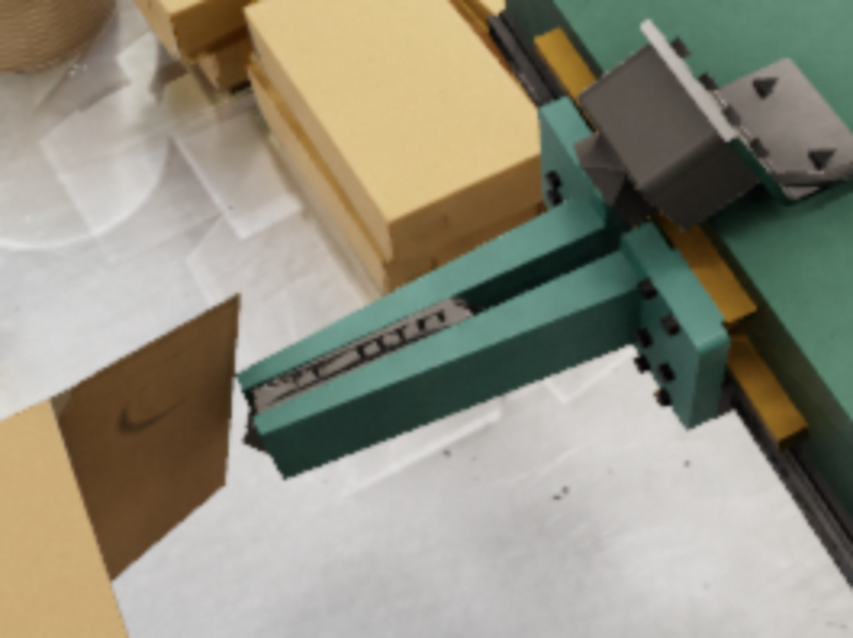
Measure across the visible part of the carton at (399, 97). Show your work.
Physical size ≈ 9.3 cm
Endpoints: (318, 151), (482, 44)
Apparent size = √((482 − 318)² + (151 − 44)²) = 196 px
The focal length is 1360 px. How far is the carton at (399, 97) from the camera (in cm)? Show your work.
Depth = focal length × physical size / apparent size = 1360 × 9.3 / 196 = 64.5 cm
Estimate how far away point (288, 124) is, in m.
0.69
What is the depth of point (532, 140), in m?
0.61
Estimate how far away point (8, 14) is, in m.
0.75
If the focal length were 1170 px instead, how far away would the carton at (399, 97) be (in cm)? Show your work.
Depth = focal length × physical size / apparent size = 1170 × 9.3 / 196 = 55.5 cm
